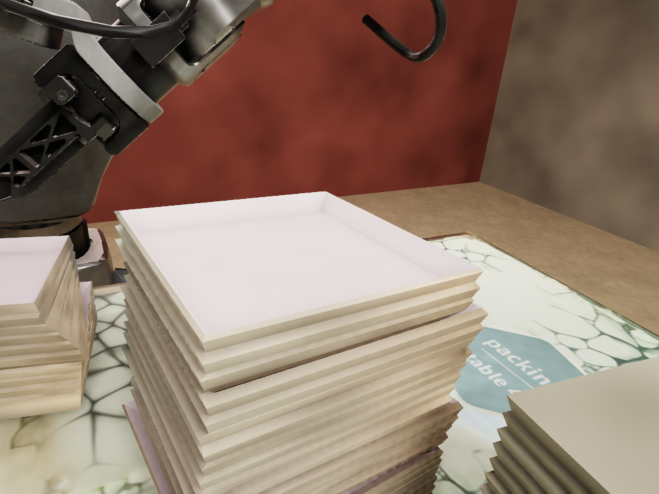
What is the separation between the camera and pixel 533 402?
14.6 centimetres

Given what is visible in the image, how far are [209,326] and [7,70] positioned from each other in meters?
0.320

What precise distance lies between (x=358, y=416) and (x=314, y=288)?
0.051m

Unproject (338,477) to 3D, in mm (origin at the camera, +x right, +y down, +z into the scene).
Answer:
(4, 90, 190)

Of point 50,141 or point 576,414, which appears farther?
point 50,141

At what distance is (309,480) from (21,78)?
354 mm

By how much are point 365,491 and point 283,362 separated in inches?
3.61

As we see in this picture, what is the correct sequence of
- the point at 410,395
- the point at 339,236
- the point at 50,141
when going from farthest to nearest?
the point at 50,141 > the point at 339,236 > the point at 410,395

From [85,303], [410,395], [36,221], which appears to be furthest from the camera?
[36,221]

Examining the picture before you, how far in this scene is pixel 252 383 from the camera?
145 mm

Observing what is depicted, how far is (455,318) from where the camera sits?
0.631 feet

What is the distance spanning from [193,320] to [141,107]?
197 millimetres

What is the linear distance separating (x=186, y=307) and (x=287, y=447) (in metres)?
0.062

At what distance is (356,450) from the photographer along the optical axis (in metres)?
0.191

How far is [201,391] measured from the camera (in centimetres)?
14.0

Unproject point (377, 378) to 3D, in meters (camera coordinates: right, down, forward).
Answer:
(0.017, 0.048, 0.179)

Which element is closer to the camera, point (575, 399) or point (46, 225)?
point (575, 399)

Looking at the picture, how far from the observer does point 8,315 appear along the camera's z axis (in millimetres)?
244

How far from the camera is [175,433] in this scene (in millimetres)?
164

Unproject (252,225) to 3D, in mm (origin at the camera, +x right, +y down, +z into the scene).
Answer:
(-36, -10, 223)

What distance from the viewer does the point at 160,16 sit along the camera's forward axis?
10.24 inches

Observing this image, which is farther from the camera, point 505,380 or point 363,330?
point 505,380

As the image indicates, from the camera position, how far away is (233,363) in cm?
13.7
